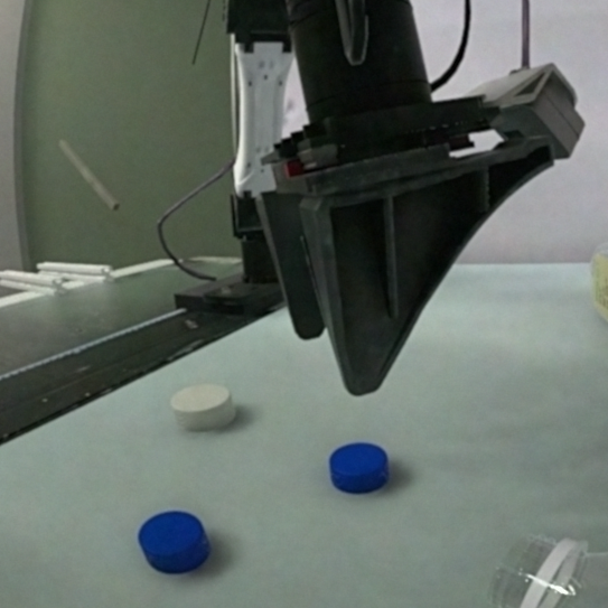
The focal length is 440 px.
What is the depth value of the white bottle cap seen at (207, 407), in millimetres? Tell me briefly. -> Maybe 276 millimeters.
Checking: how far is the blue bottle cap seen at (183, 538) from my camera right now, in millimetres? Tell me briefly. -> Its depth is about 164 millimeters.
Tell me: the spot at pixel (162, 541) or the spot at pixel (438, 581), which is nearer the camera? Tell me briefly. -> The spot at pixel (438, 581), by the look of it.
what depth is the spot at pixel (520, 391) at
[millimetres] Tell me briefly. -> I'd estimate 271 millimeters.
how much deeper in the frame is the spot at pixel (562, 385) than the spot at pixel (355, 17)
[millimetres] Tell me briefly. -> That's about 154 millimeters.
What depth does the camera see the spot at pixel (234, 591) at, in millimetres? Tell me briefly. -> It's roughly 148 millimeters from the lens.
